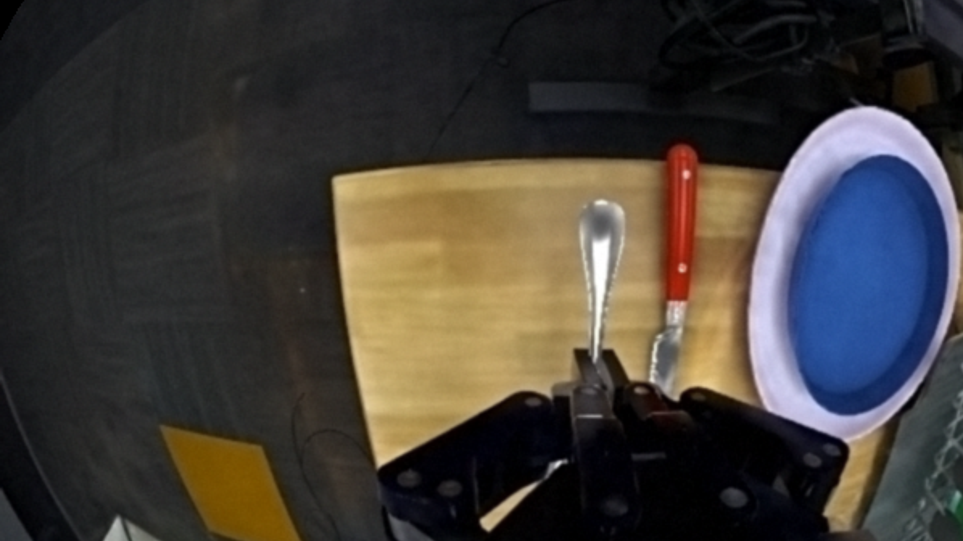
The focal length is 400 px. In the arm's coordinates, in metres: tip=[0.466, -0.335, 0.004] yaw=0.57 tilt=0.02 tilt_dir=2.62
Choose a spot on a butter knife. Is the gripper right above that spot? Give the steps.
Butter knife: at (683, 229)
Where the gripper would land: (573, 327)
Gap right in the picture ~ 0.056 m
Gap up in the picture ~ 0.059 m
Picture right, in the arm's axes = (cos(yaw), sin(yaw)) = (cos(0.57), sin(0.57)) = (0.842, 0.540)
Picture up, in the arm's axes = (-sin(yaw), cos(yaw)) = (-0.540, 0.842)
Move = gap right * picture right + gap up * picture up = 0.056 * (0.842, 0.540) + 0.059 * (-0.540, 0.842) = (0.015, 0.080) m
Goal = tip + move = (0.466, -0.335) + (0.015, 0.080) = (0.481, -0.255) m
Distance to move = sqrt(0.015**2 + 0.080**2) = 0.081 m
Lined up (within 0.02 m)? 0.081 >= 0.02, so no
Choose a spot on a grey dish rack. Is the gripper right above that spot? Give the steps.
Grey dish rack: at (910, 470)
Where the gripper would land: (573, 327)
Gap right in the picture ~ 0.367 m
Gap up in the picture ~ -0.144 m
Picture right, in the arm's axes = (cos(yaw), sin(yaw)) = (cos(0.57), sin(0.57)) = (0.842, 0.540)
Picture up, in the arm's axes = (-sin(yaw), cos(yaw)) = (-0.540, 0.842)
Move = gap right * picture right + gap up * picture up = 0.367 * (0.842, 0.540) + (-0.144) * (-0.540, 0.842) = (0.387, 0.077) m
Goal = tip + move = (0.466, -0.335) + (0.387, 0.077) = (0.853, -0.258) m
Distance to move = sqrt(0.387**2 + 0.077**2) = 0.395 m
Lined up (within 0.02 m)? 0.395 >= 0.02, so no
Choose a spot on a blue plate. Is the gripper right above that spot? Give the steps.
Blue plate: at (862, 289)
Where the gripper would land: (573, 327)
Gap right in the picture ~ 0.212 m
Gap up in the picture ~ 0.032 m
Picture right, in the arm's axes = (cos(yaw), sin(yaw)) = (cos(0.57), sin(0.57)) = (0.842, 0.540)
Picture up, in the arm's axes = (-sin(yaw), cos(yaw)) = (-0.540, 0.842)
Move = gap right * picture right + gap up * picture up = 0.212 * (0.842, 0.540) + 0.032 * (-0.540, 0.842) = (0.161, 0.141) m
Goal = tip + move = (0.466, -0.335) + (0.161, 0.141) = (0.627, -0.194) m
Distance to move = sqrt(0.161**2 + 0.141**2) = 0.214 m
Lined up (within 0.02 m)? 0.214 >= 0.02, so no
